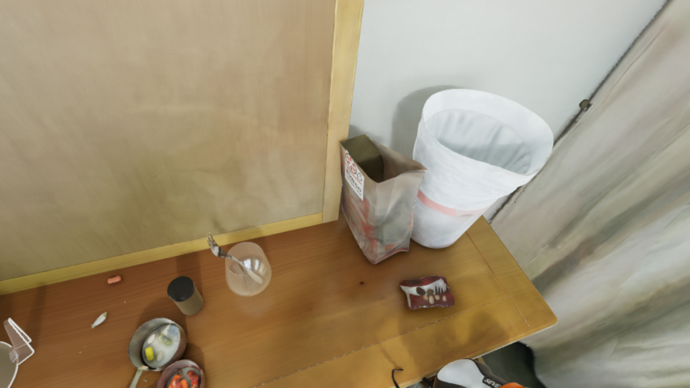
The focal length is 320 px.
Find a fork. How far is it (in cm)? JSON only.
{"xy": [220, 252], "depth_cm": 59.5}
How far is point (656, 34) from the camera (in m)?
0.817
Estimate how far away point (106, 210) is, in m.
0.566
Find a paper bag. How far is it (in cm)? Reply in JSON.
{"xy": [372, 207], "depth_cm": 60.3}
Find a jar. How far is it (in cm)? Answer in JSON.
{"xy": [197, 304], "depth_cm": 62.5}
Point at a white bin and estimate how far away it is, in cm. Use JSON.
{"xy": [505, 155], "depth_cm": 68.4}
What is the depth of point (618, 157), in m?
0.970
